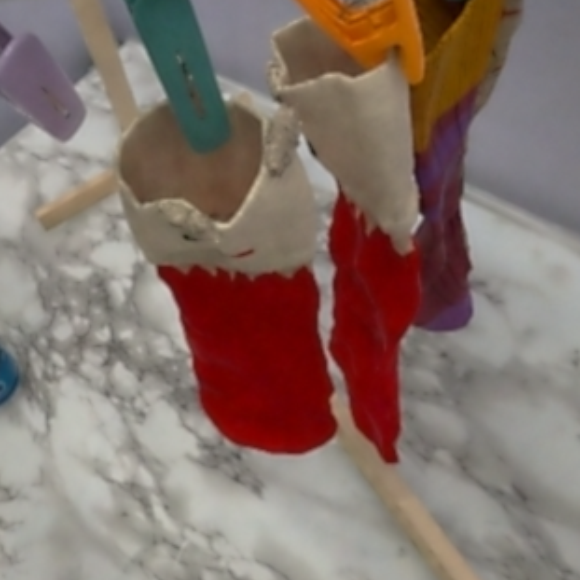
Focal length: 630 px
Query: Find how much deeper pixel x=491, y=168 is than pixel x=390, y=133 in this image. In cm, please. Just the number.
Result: 40.1
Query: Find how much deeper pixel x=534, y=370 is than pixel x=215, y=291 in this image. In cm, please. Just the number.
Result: 26.2
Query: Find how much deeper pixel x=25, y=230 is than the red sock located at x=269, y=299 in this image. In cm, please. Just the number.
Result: 39.1
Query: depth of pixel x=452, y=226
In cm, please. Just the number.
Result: 40.3
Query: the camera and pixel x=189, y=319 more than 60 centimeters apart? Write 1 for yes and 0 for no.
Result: 0
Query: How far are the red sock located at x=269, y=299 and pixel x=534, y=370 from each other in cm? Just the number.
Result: 32.5
